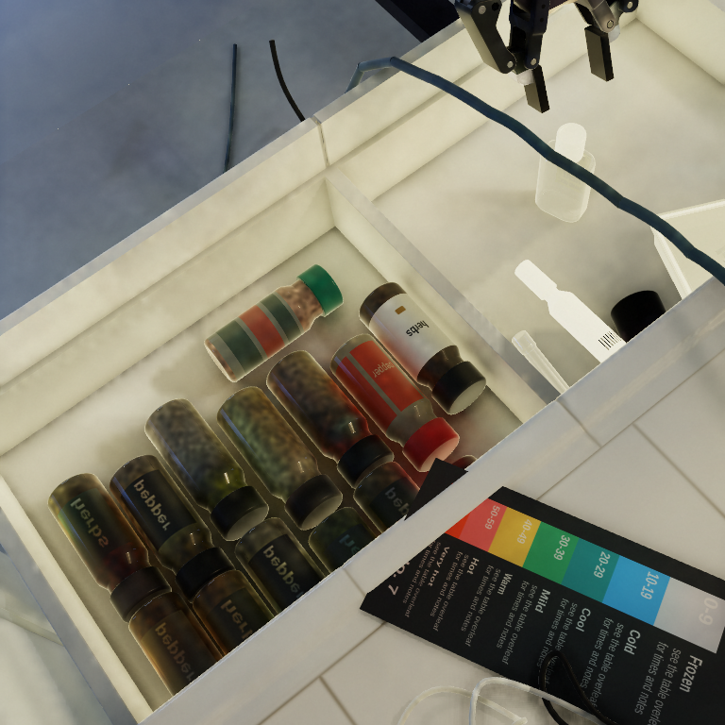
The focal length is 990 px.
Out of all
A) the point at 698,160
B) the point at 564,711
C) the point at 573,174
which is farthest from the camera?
the point at 698,160

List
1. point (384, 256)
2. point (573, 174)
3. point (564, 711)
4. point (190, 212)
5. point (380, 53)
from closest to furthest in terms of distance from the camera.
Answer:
1. point (564, 711)
2. point (573, 174)
3. point (190, 212)
4. point (384, 256)
5. point (380, 53)

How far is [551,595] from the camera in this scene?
1.735 feet

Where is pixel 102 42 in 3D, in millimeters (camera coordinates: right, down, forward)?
(-523, -642, 1988)

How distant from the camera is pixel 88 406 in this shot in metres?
0.807

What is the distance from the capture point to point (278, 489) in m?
0.720

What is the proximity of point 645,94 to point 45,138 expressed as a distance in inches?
52.53

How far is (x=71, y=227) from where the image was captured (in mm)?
1797

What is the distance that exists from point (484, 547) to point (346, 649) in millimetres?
93

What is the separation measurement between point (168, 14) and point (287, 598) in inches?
63.87

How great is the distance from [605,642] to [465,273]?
0.385m

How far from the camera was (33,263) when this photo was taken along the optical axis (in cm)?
177.0

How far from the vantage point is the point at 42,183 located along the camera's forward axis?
1.847 meters

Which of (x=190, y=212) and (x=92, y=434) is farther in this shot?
(x=92, y=434)

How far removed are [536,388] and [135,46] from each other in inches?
60.81

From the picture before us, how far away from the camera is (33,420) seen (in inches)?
30.95

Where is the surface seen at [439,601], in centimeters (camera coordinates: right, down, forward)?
(4.1, 12.9, 53.2)

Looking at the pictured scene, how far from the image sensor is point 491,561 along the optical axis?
1.770 feet

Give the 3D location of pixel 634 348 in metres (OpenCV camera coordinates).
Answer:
(0.161, -0.008, 0.586)

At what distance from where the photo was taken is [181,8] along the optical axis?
6.594ft

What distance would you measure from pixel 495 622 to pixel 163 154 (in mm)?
1494

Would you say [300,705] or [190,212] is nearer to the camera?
[300,705]

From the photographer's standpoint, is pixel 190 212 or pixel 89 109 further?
pixel 89 109
